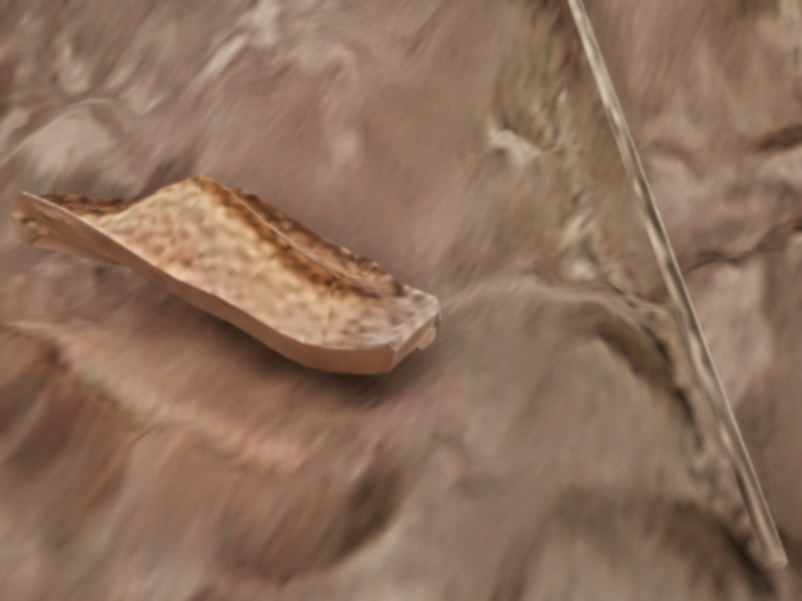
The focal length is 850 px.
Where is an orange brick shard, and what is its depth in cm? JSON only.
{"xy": [293, 279], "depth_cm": 14.9}
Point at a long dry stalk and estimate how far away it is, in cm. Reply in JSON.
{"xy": [771, 544], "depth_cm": 11.9}
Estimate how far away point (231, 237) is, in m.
0.150
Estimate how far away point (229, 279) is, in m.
0.147
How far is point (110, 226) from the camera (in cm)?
15.6
